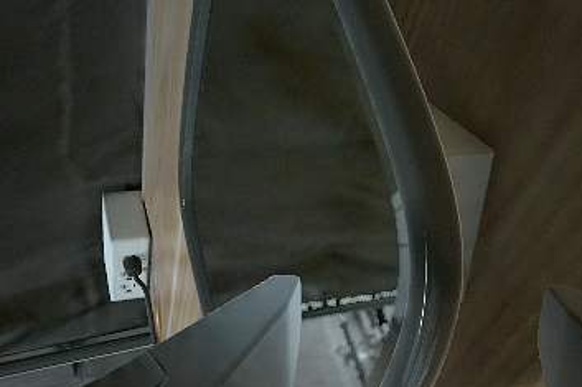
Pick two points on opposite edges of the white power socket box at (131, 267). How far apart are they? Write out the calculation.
Real size ≈ 5.4 cm
Opposite edges: (105, 269), (151, 267)
Size in the image = √((151 - 105)² + (269 - 267)²) = 46 px
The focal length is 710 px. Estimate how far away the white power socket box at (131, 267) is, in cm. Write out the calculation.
Distance = focal length × real size / size in the image = 710 × 5.4 / 46 = 83.3 cm
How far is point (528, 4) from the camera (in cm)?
17.3
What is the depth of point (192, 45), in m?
0.230
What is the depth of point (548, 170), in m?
0.175
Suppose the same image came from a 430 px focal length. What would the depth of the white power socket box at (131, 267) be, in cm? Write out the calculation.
Distance = focal length × real size / size in the image = 430 × 5.4 / 46 = 50.5 cm
